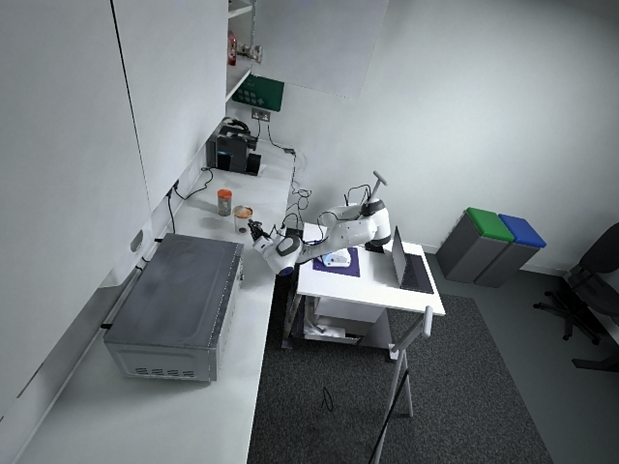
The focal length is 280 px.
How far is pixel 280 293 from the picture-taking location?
93.41 inches

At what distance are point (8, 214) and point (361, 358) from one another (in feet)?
7.06

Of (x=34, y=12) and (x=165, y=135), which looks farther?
(x=165, y=135)

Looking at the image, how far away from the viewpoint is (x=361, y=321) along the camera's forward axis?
1831 mm

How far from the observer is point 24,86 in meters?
0.28

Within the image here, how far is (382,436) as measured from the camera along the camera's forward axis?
1.49m

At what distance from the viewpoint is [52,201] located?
345 mm

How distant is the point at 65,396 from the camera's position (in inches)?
34.55

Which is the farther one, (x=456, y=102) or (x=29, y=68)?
(x=456, y=102)

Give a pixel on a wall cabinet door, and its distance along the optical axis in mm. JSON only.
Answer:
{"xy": [156, 44], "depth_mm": 496}

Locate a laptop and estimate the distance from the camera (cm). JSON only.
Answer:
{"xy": [420, 282], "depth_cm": 174.5}

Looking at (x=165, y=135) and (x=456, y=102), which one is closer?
(x=165, y=135)

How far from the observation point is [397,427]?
1.78m

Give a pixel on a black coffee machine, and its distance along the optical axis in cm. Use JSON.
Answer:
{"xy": [235, 149], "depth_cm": 182.4}

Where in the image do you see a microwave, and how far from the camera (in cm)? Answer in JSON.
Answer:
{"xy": [169, 300], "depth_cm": 88.7}

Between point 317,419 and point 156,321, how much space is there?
4.520 feet

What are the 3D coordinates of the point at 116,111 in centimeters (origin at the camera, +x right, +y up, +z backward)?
(-27.9, 17.6, -42.7)

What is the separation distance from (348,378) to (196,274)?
148.2cm

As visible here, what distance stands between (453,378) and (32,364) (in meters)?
2.47

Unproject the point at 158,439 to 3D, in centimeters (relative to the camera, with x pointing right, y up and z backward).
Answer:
(-43.3, -60.2, -84.0)

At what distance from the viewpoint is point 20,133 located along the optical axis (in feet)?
0.95
